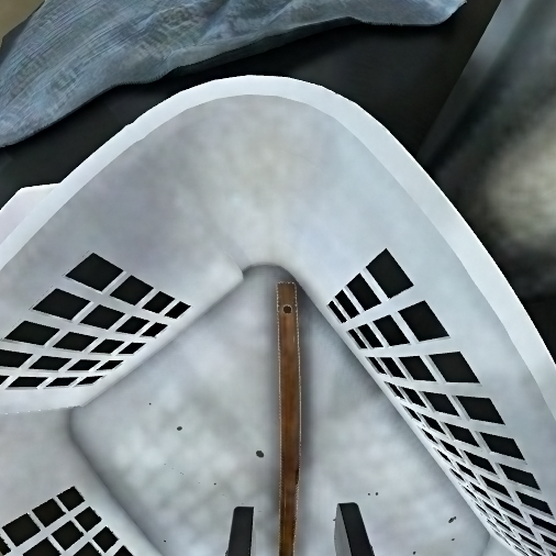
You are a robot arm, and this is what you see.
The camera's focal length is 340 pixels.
shift to point the jaws at the spot at <337, 69> (mm; count left and down as positive) = [-34, -218]
gripper approach distance the wooden spoon at <292, 424> (mm) = 50
end effector lateral offset to the spot at <377, 459> (mm; positive means left) = -45
the spot at <275, 546> in-plane fingertip correction (mm; positive means left and down) = [7, 62]
end effector to the spot at <275, 546> axial (mm) = 45
